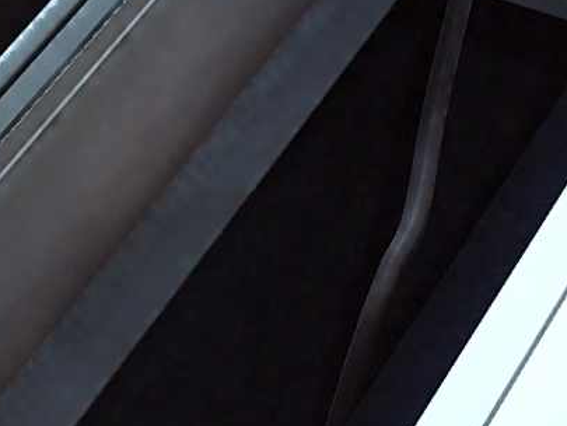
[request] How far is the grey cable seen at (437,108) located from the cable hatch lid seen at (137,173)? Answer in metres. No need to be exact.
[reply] 0.08 m
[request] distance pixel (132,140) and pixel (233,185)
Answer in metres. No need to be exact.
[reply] 0.04 m
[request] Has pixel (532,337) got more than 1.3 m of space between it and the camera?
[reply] no
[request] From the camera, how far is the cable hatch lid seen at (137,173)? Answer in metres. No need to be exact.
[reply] 0.80 m
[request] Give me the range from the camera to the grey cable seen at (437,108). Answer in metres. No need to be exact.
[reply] 0.83 m
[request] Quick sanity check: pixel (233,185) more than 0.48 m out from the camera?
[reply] yes
